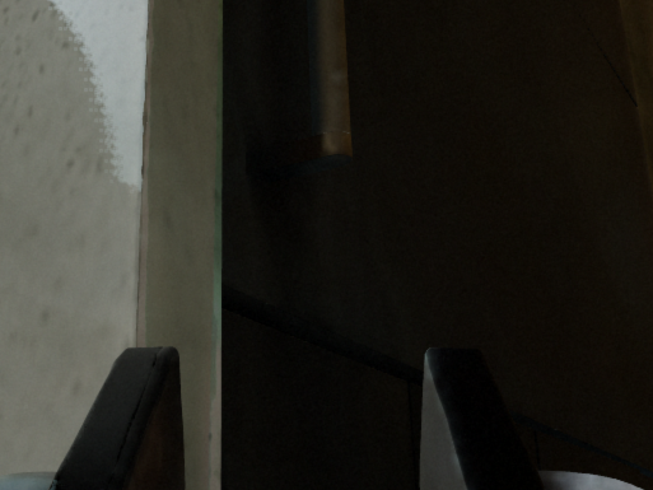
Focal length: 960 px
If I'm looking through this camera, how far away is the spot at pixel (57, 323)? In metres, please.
~0.252 m
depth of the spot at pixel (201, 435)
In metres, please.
~0.249 m
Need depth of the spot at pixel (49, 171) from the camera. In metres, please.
~0.272 m
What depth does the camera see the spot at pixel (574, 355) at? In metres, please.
~0.629 m
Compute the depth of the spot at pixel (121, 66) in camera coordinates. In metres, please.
~0.269 m
